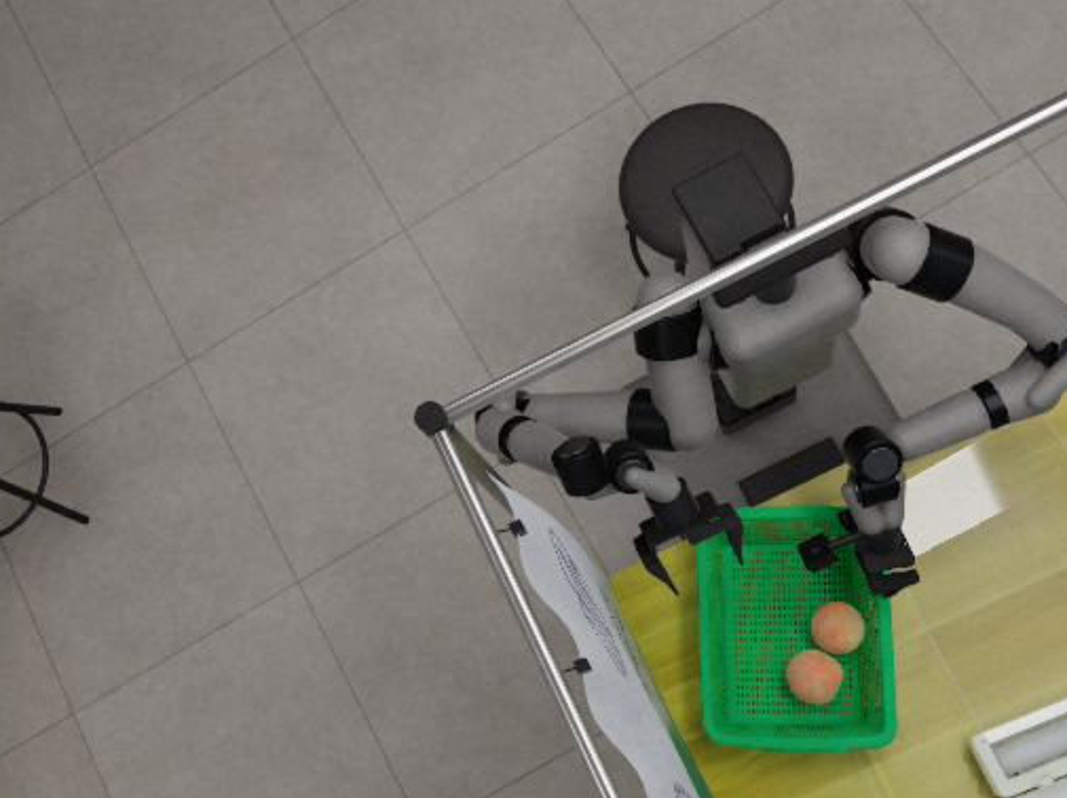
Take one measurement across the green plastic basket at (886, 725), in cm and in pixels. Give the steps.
True span ≈ 35.8 cm
Edges: (791, 506), (800, 751)
Apparent span = √((800 - 791)² + (751 - 506)²) = 245 px
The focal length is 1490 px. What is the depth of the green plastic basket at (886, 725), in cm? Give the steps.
Depth = focal length × true span / apparent span = 1490 × 35.8 / 245 = 217.7 cm
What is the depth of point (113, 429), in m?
3.539
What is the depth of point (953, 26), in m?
3.233
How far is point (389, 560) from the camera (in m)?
3.271
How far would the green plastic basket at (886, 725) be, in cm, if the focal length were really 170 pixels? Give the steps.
Depth = focal length × true span / apparent span = 170 × 35.8 / 245 = 24.8 cm
